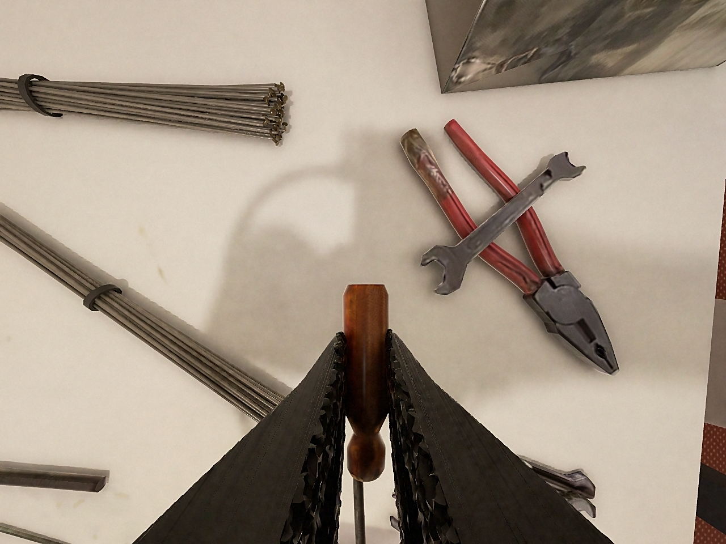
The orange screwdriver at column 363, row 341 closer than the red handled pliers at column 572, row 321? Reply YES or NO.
YES.
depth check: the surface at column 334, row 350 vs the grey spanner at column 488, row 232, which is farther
grey spanner at column 488, row 232
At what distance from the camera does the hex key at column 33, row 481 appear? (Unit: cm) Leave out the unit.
14.7
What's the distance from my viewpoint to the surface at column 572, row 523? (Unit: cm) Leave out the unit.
3.1
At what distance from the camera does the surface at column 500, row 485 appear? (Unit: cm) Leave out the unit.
3.5
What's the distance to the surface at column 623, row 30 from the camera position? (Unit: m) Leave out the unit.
0.152
